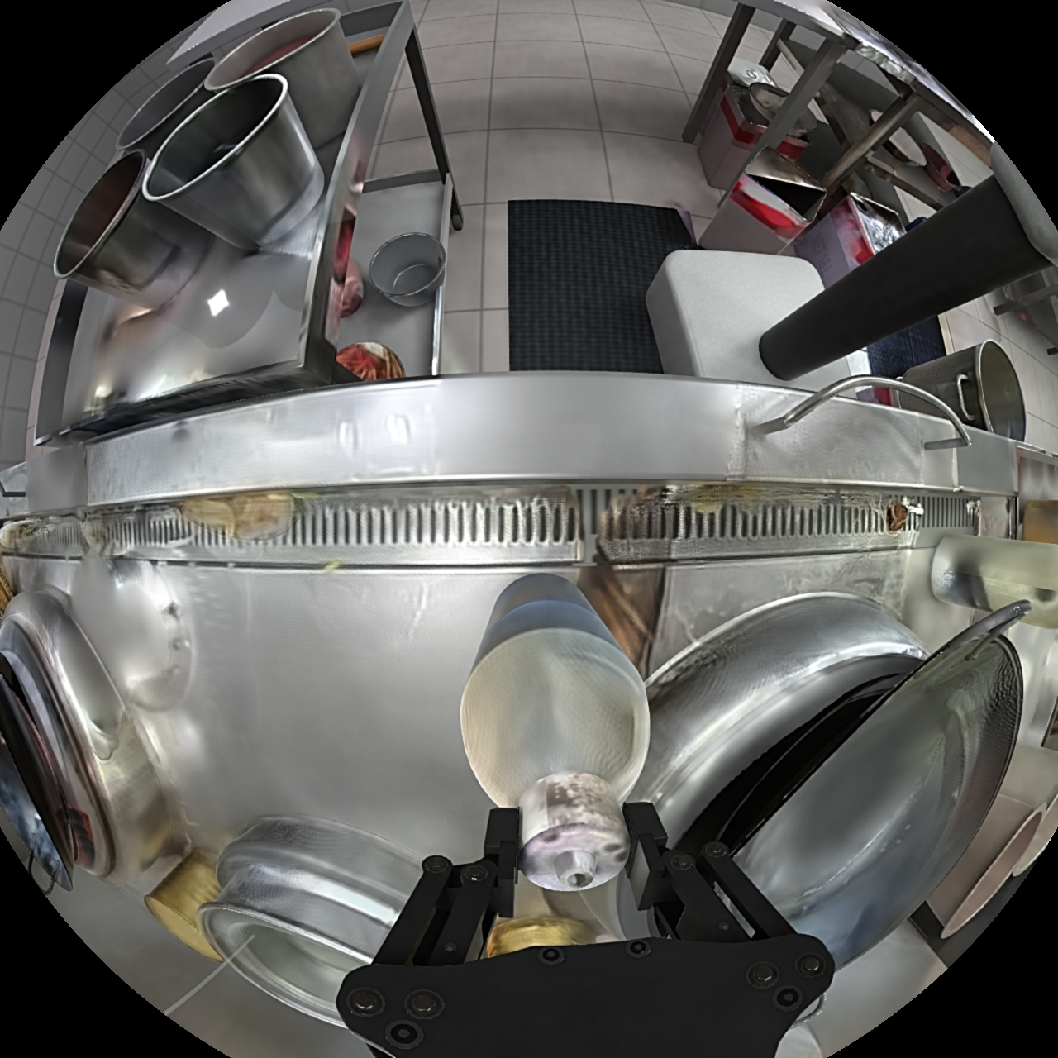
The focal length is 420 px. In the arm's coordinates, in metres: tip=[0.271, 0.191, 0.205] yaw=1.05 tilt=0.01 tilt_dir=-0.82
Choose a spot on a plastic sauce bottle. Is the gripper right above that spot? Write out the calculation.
Plastic sauce bottle: pixel (542, 654)
Spot straight below the gripper: (543, 611)
Error right in the picture ≈ -0.007 m
Error up in the picture ≈ 0.036 m (measured parallel to the ground, though from here the point appears below the landing spot)
Picture right, in the arm's axes = (cos(yaw), sin(yaw)) = (cos(1.05), sin(1.05)) = (0.498, 0.867)
Picture up, in the arm's axes = (-sin(yaw), cos(yaw)) = (-0.867, 0.498)
Move = error right · picture right + error up · picture up = -0.007 · (0.498, 0.867) + 0.036 · (-0.867, 0.498) = (-0.035, 0.012) m
Target = tip + move = (0.271, 0.191) + (-0.035, 0.012) = (0.236, 0.203) m
Length of the move = √((-0.035)² + 0.012²) = 0.037 m
Lined up (within 0.02 m)? 0.037 ≥ 0.02, so no
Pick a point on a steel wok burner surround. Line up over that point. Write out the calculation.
Steel wok burner surround: pixel (764, 640)
Spot straight below the gripper: (543, 611)
Error right in the picture ≈ 0.197 m
Error up in the picture ≈ -0.025 m
Picture right, in the arm's axes = (cos(yaw), sin(yaw)) = (cos(1.05), sin(1.05)) = (0.498, 0.867)
Picture up, in the arm's axes = (-sin(yaw), cos(yaw)) = (-0.867, 0.498)
Move = error right · picture right + error up · picture up = 0.197 · (0.498, 0.867) + (-0.025) · (-0.867, 0.498) = (0.120, 0.158) m
Target = tip + move = (0.271, 0.191) + (0.120, 0.158) = (0.391, 0.349) m
Length of the move = √(0.120² + 0.158²) = 0.198 m
Lined up already (within 0.02 m)? 0.198 ≥ 0.02, so no
